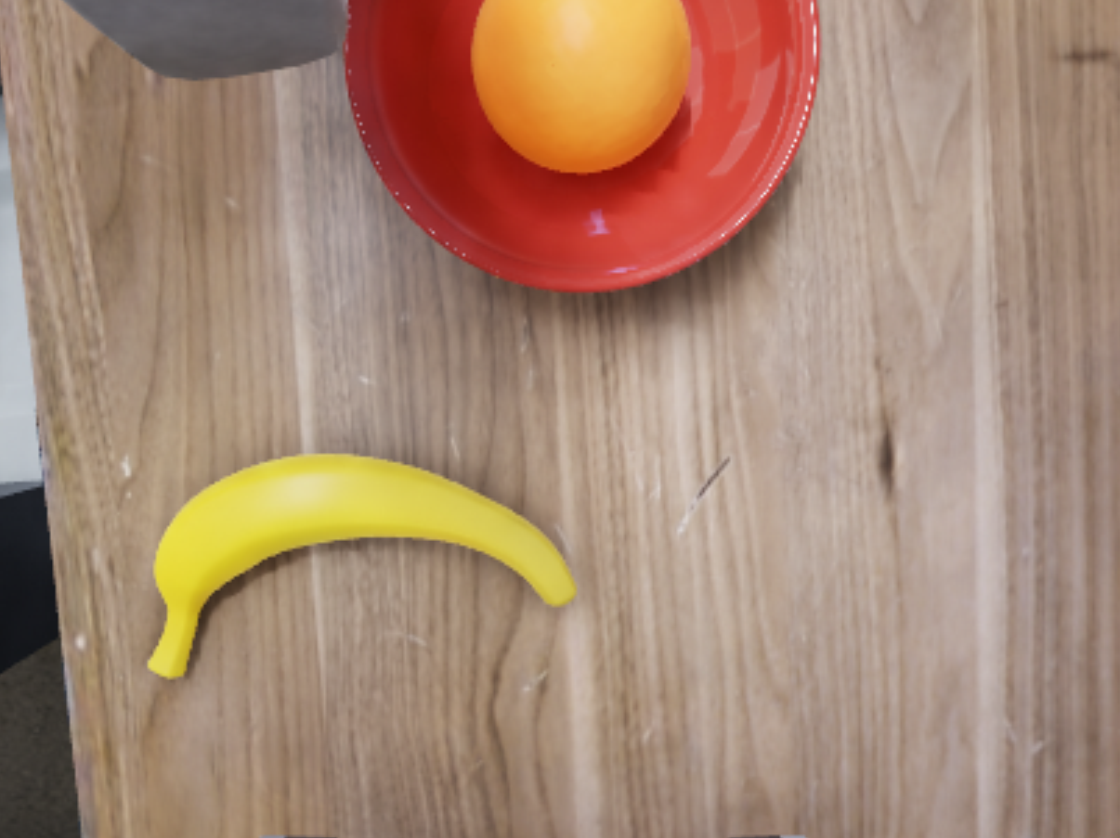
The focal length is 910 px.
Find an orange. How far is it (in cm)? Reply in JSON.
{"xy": [597, 43], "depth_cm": 28.8}
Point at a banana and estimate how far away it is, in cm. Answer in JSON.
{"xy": [190, 569], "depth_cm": 35.2}
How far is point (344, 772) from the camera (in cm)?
39.2
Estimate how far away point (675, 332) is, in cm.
37.6
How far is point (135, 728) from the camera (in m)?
0.389
